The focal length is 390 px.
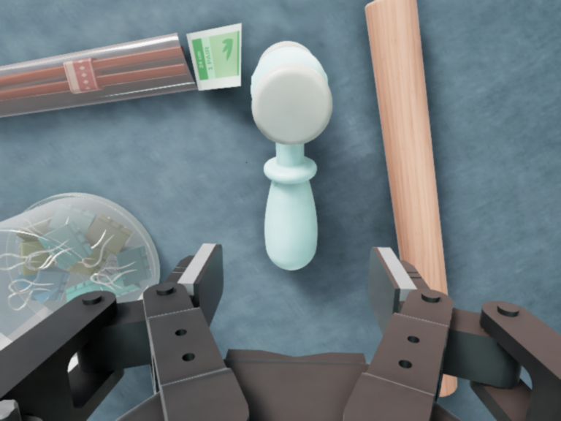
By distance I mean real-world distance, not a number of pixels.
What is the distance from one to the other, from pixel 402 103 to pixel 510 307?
130mm

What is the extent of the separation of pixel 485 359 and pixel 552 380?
0.074ft

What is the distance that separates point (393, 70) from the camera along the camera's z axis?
20.1cm

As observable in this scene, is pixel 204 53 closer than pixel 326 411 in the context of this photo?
No

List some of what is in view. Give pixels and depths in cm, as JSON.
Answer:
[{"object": "clear round box", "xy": [105, 202], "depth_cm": 24.6}, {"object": "red brown chopsticks", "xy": [65, 90], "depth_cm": 22.5}, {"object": "teal toy hammer", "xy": [284, 71], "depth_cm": 15.5}, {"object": "brown wooden stick", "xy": [404, 145], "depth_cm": 21.1}]

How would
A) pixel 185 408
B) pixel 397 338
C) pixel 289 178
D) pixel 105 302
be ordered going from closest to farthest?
pixel 185 408
pixel 397 338
pixel 105 302
pixel 289 178

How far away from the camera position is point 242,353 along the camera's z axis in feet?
0.293

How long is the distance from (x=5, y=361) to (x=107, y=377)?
0.097 feet

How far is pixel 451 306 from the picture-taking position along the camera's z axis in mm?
106

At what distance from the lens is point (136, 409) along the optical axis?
0.238 ft

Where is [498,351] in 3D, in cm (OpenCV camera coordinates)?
(5.6, 3.6, 10.1)

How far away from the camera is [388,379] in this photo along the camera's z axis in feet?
0.232

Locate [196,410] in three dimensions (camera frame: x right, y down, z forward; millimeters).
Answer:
(-13, 31, 61)

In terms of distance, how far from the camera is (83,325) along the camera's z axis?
96 mm

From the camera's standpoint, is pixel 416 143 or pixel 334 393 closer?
pixel 334 393

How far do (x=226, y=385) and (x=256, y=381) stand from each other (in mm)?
15

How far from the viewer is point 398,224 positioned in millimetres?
232

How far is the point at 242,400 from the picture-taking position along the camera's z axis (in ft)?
0.206
